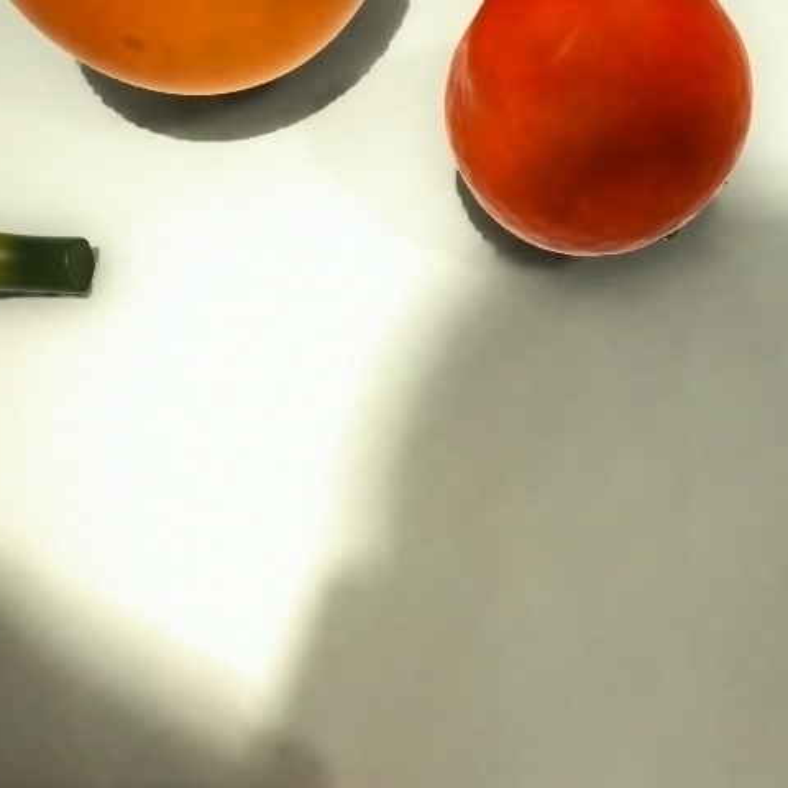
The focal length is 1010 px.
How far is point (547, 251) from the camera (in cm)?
17.2
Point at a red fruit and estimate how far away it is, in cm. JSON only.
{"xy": [554, 123], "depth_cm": 13.3}
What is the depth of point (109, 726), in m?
0.157
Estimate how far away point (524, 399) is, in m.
0.164
